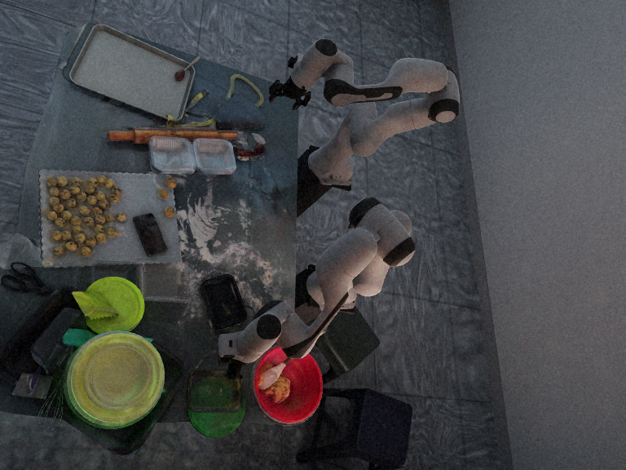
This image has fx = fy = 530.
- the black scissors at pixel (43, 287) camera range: 1.62 m.
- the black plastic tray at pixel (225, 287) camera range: 1.92 m.
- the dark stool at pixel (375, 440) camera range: 2.32 m.
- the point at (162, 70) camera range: 2.13 m.
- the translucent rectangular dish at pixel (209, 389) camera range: 1.74 m.
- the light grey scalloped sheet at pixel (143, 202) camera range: 1.88 m.
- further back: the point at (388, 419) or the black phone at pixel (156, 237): The point at (388, 419).
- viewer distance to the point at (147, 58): 2.12 m.
